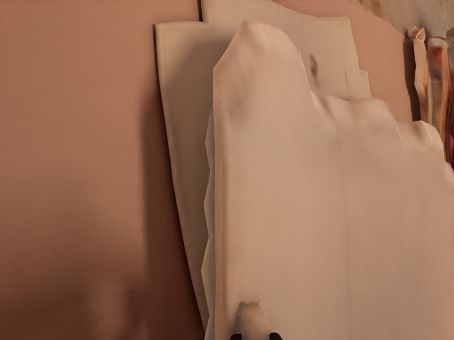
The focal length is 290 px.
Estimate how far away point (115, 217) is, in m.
0.13
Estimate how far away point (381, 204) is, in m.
0.19
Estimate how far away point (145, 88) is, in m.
0.15
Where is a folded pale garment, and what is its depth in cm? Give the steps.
Pixel: (444, 95)
Endpoints: (432, 100), (452, 100)
Size in the image = 452 - 432 = 20 px
True size ~ 2.4 cm
Distance = focal length * true size / size in the image = 290 * 2.4 / 20 = 34.8 cm
